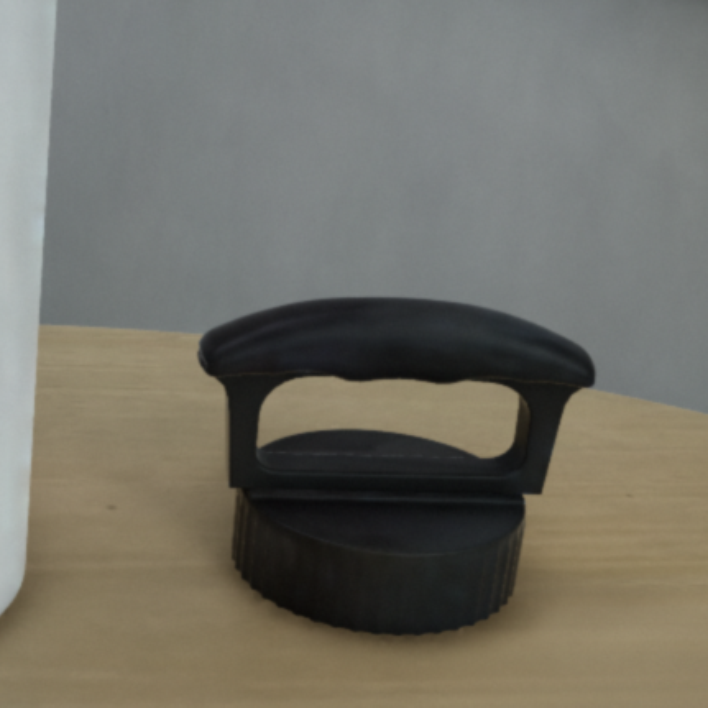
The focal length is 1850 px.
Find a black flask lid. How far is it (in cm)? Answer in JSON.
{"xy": [337, 496], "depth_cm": 42.6}
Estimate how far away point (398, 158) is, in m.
0.875
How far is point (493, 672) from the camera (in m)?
0.402
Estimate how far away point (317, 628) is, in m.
0.412
